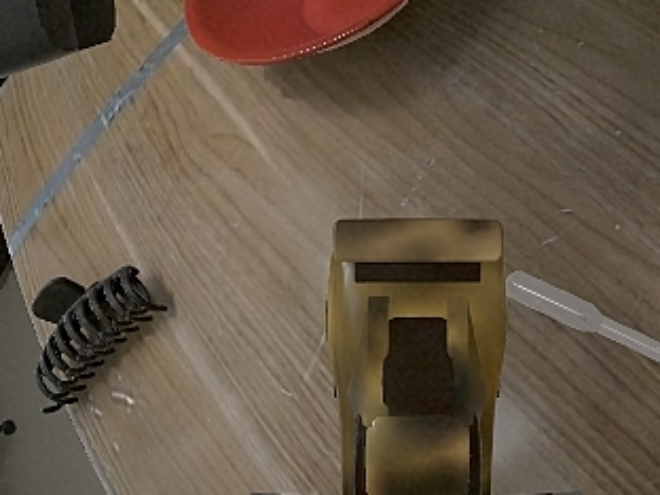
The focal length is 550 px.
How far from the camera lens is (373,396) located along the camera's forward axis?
0.225 ft

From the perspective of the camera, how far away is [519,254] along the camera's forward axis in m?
0.228

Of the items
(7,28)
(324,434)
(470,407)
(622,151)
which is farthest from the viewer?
(324,434)

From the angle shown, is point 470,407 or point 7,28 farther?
point 470,407

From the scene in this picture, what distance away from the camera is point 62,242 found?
38.0cm

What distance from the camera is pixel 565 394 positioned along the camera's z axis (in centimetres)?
20.4

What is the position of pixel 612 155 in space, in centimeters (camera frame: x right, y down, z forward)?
(12.3, -4.2, 22.0)

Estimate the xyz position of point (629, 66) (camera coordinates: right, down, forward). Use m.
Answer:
(0.139, -0.088, 0.225)

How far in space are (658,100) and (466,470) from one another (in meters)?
0.222

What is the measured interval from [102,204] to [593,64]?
31.8 cm

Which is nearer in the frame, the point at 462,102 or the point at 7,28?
the point at 7,28

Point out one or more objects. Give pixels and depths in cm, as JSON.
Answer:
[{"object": "clear plastic pipette", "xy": [527, 295], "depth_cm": 21.1}, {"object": "gold toy car", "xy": [422, 451], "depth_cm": 6.6}]

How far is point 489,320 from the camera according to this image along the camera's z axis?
0.070 m

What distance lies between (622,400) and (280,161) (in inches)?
8.26

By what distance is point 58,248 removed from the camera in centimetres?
38.0

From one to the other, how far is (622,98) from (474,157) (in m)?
0.076

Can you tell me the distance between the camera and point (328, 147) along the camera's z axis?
11.37 inches

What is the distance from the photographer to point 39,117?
1.475 ft
